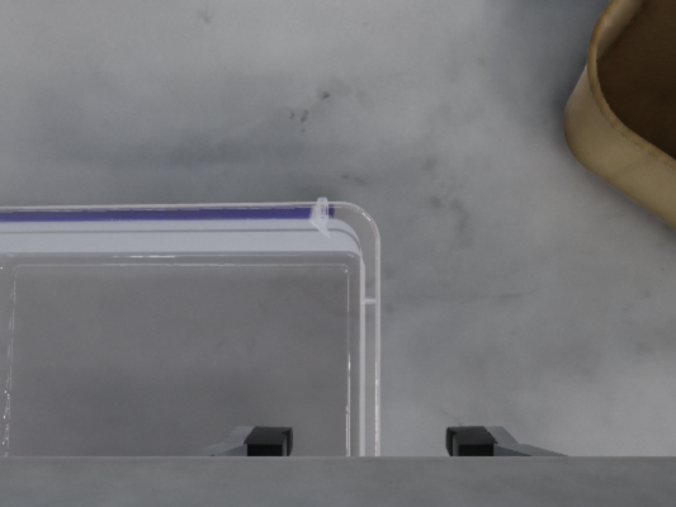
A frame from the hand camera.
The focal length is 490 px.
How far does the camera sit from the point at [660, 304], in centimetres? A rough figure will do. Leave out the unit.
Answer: 19
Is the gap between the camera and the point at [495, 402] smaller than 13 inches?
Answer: Yes.
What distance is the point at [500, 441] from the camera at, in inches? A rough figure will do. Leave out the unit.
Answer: 4
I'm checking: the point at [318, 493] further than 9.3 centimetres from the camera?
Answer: No.
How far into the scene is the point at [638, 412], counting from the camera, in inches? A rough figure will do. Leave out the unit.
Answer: 8
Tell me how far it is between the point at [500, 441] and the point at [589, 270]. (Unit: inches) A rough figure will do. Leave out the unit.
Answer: 5
